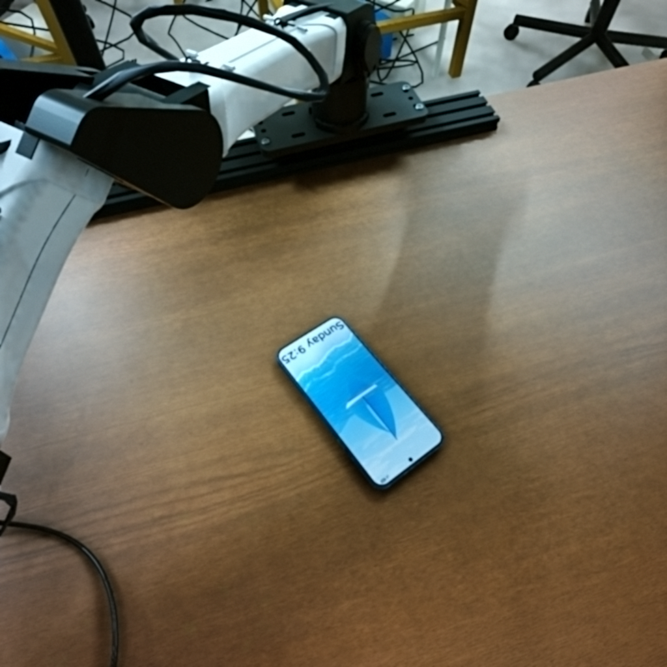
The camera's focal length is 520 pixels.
the blue screen phone @ (326, 370) vs the black charger cable @ (100, 567), which is further away
blue screen phone
point (35, 533) vs point (325, 247), which is further away
point (325, 247)
point (79, 592) vs point (563, 363), which is further away
point (563, 363)
How far does point (383, 497) lie from the point of view of this shot? Answer in inches.
16.8
How far apart are point (35, 533) and the black charger cable @ (100, 567) in real space, point to point? Answer in inches.
2.6
